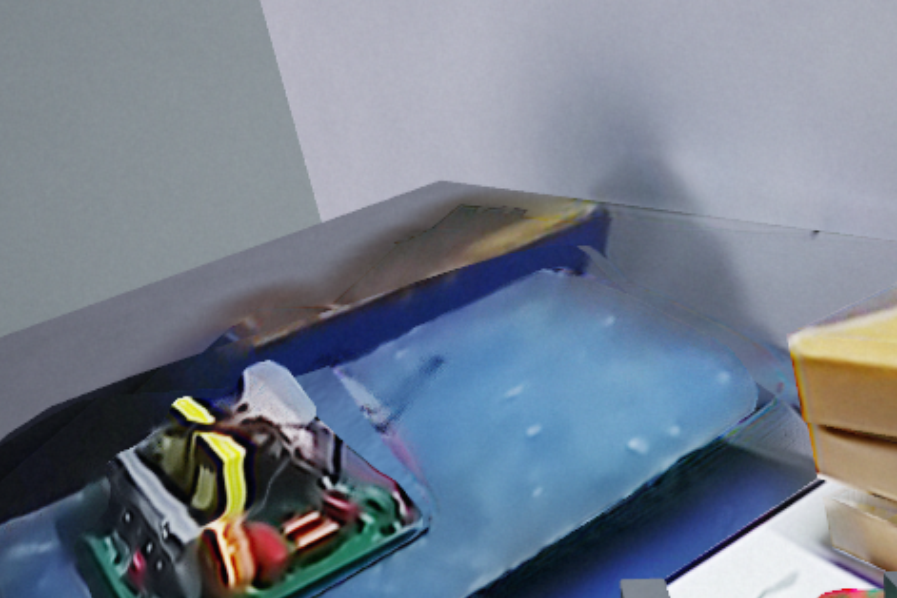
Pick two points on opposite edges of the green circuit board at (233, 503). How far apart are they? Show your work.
Actual size ≈ 17.0 cm
Edges: (87, 587), (343, 441)
Size in pixels = √((343 - 87)² + (587 - 441)²) = 295 px
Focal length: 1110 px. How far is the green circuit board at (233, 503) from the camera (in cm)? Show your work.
Distance from the camera = focal length · actual size / size in pixels = 1110 · 17.0 / 295 = 64.0 cm
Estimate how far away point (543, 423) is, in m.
0.774
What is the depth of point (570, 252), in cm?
122.8
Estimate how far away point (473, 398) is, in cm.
83.5
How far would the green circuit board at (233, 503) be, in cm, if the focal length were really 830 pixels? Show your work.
Distance from the camera = focal length · actual size / size in pixels = 830 · 17.0 / 295 = 47.8 cm
